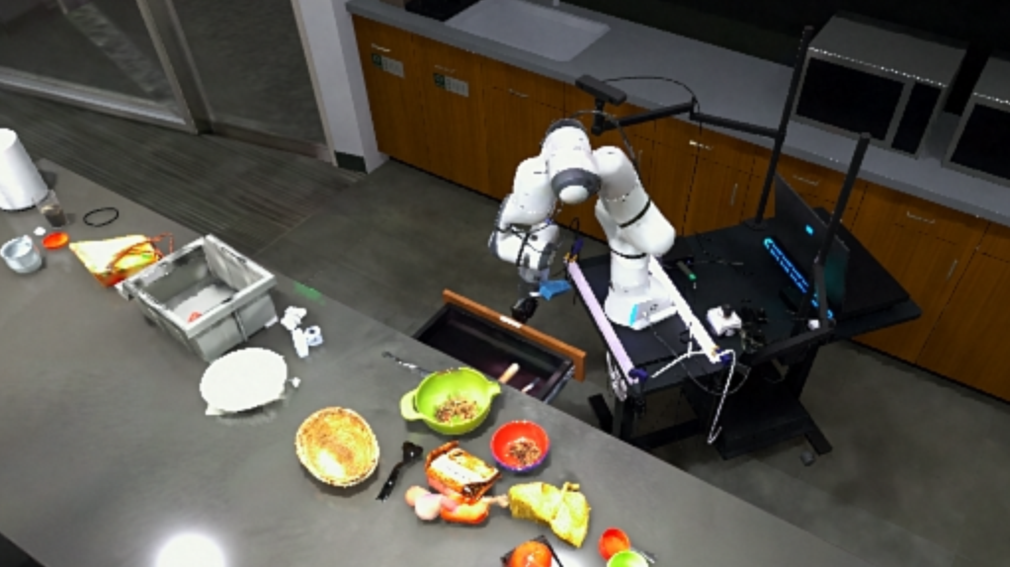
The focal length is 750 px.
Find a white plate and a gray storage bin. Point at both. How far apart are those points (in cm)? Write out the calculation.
White plate: at (248, 374), depth: about 202.6 cm
Gray storage bin: at (244, 311), depth: about 204.9 cm
Gap in the image plane: about 17.3 cm
Depth gap = 204.9 - 202.6 = 2.3 cm
Straight-line distance = sqrt(gap in the image plane^2 + depth gap^2) = sqrt(17.3^2 + 2.3^2) = 17.5 cm
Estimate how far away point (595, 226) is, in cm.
372.5
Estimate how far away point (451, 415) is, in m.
1.952
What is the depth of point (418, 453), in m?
1.865
